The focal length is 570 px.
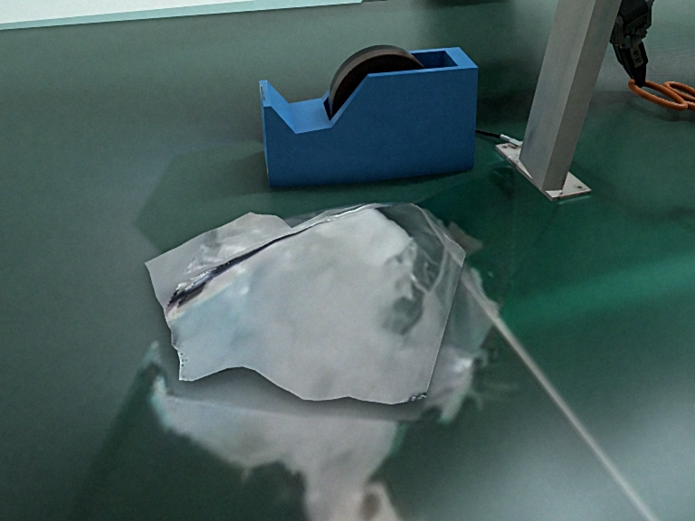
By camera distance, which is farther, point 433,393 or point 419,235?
point 419,235

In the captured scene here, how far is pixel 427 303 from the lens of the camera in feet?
1.230

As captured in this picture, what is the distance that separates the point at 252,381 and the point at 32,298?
0.555 ft

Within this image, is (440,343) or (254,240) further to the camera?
(254,240)

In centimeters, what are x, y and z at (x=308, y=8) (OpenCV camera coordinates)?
(-6.3, -40.1, 90.1)

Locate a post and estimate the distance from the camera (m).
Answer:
[570,74], 0.443 m

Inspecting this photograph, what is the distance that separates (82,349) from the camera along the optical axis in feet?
1.138

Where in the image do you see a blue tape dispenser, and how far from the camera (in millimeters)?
[396,105], 473 millimeters

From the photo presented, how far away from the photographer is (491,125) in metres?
0.601

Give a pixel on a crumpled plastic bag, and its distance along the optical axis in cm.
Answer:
(317, 305), 36.1 cm

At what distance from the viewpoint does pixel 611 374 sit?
345mm

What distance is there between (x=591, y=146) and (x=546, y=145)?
11.7 cm

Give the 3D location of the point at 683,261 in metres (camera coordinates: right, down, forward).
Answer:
(0.257, 0.001, 0.432)

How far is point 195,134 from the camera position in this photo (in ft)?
1.854

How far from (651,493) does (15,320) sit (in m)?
0.383

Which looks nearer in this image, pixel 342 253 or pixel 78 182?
pixel 342 253

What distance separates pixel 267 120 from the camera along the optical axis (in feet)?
1.510

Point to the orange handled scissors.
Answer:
(684, 100)

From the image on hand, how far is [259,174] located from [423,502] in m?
0.326

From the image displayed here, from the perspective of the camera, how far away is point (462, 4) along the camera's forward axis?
3.095 ft

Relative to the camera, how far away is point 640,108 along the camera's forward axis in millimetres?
647
